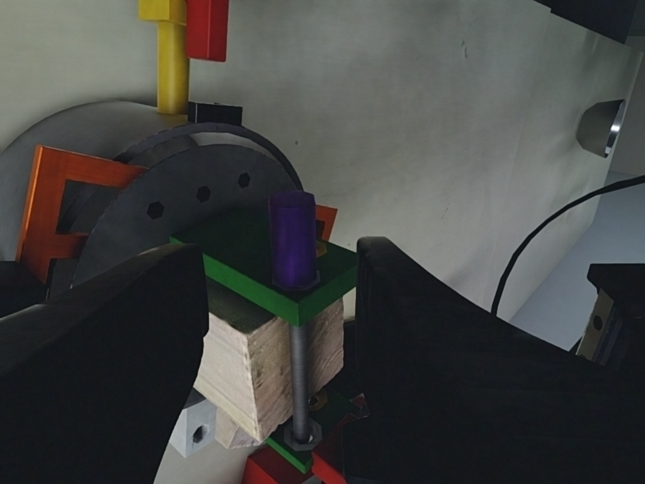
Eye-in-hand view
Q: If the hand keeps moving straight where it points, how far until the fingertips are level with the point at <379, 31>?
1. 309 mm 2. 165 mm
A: 1. 309 mm
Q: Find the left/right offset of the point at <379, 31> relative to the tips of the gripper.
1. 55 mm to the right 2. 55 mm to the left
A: 1. 55 mm to the right
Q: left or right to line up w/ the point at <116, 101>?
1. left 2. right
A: 1. left
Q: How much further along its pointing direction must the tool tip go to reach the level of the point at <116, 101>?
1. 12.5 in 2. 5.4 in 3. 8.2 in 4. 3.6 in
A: 2. 5.4 in
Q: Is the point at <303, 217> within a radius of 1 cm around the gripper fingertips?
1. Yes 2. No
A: 2. No
